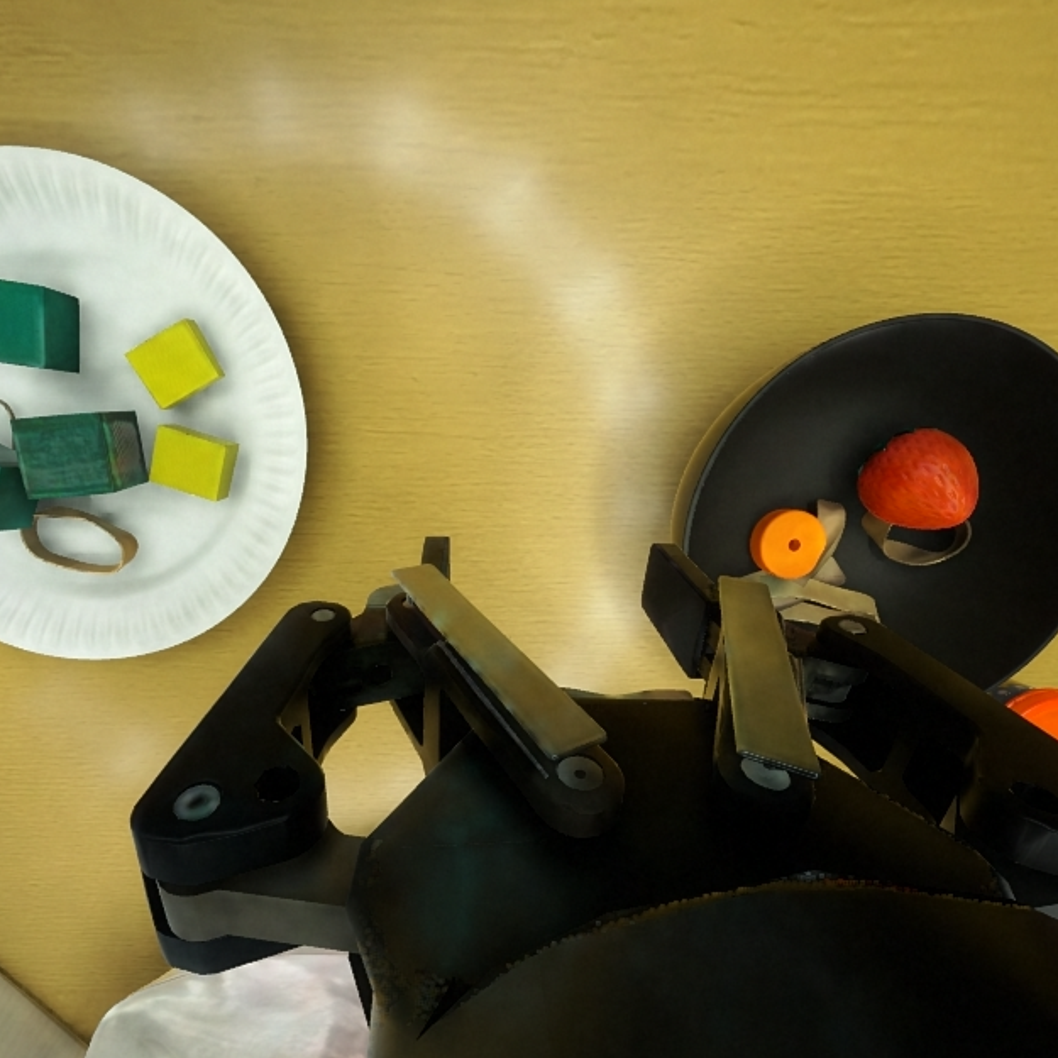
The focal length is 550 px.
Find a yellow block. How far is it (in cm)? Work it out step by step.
Position in the image: (180, 347)
Edge pixels: (144, 383), (208, 345)
Size in the image = √((208 - 144)² + (383 - 345)²) = 74 px
Real size ≈ 3.4 cm
Depth = focal length × real size / size in the image = 550 × 3.4 / 74 = 25.3 cm
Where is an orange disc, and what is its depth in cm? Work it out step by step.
Position in the image: (779, 556)
Edge pixels: (755, 526), (819, 558)
Size in the image = √((819 - 755)² + (558 - 526)²) = 72 px
Real size ≈ 3.5 cm
Depth = focal length × real size / size in the image = 550 × 3.5 / 72 = 26.7 cm
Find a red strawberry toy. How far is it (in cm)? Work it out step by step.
Position in the image: (942, 478)
Edge pixels: (917, 428), (917, 527)
Size in the image = 527 - 428 = 99 px
Real size ≈ 4.4 cm
Depth = focal length × real size / size in the image = 550 × 4.4 / 99 = 24.4 cm
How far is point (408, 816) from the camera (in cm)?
7.3
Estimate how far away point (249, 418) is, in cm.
26.5
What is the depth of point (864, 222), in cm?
25.7
